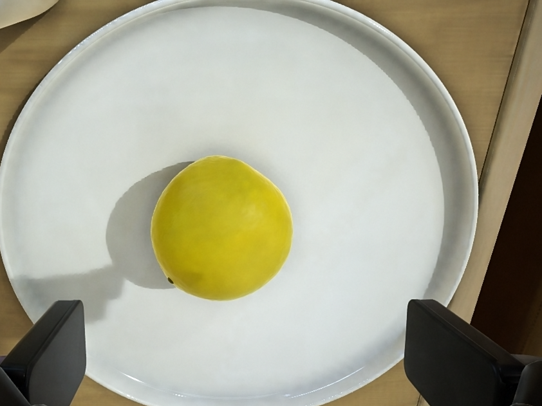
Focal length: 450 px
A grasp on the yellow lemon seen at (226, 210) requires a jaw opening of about 7 cm.
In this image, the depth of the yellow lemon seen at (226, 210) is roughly 20 cm.
